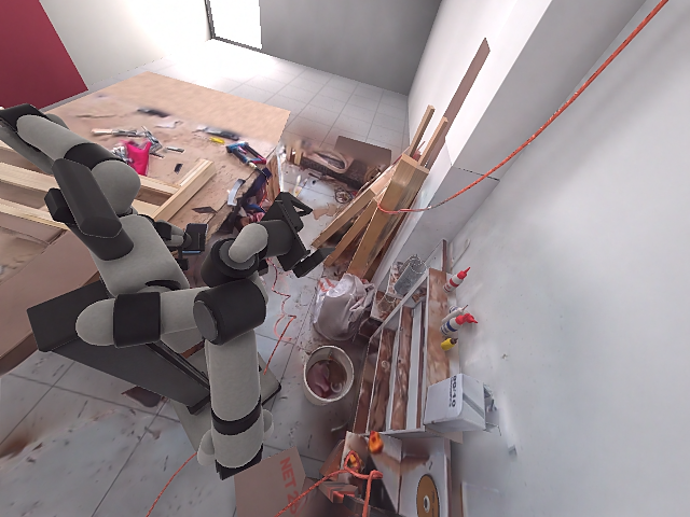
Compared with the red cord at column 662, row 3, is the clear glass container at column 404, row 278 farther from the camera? yep
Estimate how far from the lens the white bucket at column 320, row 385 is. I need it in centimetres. 143.3 centimeters
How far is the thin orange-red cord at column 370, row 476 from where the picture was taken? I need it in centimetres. 42.6 centimeters
